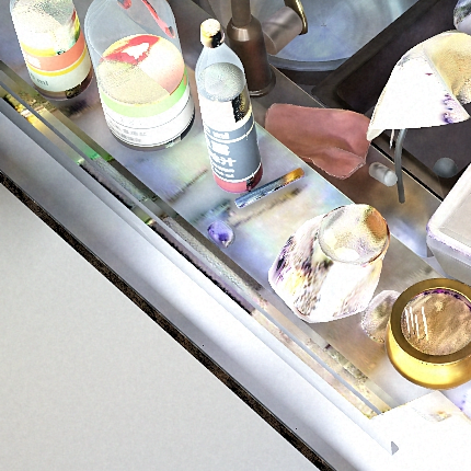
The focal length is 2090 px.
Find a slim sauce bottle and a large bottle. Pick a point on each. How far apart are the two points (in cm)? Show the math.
Slim sauce bottle: pixel (227, 96), depth: about 219.8 cm
Large bottle: pixel (138, 67), depth: about 225.0 cm
Gap across the image: about 10.7 cm
Depth gap = 225.0 - 219.8 = 5.2 cm
Total distance = sqrt(gap across the image^2 + depth gap^2) = sqrt(10.7^2 + 5.2^2) = 11.9 cm
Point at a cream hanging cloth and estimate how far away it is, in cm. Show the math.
Location: (440, 93)
Edge pixels: (413, 47), (451, 123)
Size in the image = sqrt((451 - 413)^2 + (123 - 47)^2) = 85 px
Real size: about 9.8 cm
Distance = focal length * real size / size in the image = 2090 * 9.8 / 85 = 241.0 cm
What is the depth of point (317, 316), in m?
2.203
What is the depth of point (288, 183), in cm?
235.2
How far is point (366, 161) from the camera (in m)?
2.520
